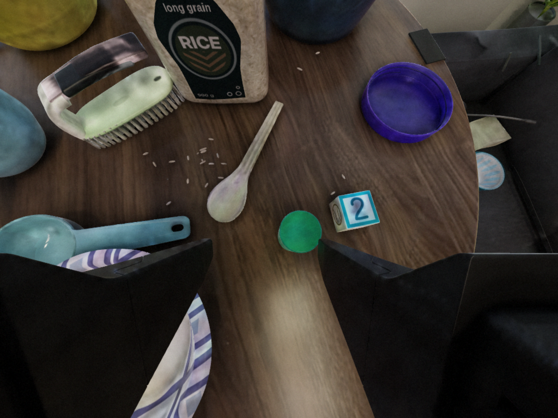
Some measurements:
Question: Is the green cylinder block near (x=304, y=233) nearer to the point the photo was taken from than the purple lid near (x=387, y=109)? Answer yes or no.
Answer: yes

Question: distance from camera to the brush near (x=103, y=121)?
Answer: Somewhere near 18.7 cm.

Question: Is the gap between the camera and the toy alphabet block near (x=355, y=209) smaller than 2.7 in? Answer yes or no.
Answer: no

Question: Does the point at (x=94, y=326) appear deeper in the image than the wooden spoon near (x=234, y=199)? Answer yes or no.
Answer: no

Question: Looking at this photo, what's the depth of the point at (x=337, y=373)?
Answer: 16.5 cm.

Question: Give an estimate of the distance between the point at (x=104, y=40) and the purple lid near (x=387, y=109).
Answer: Approximately 35.6 cm.

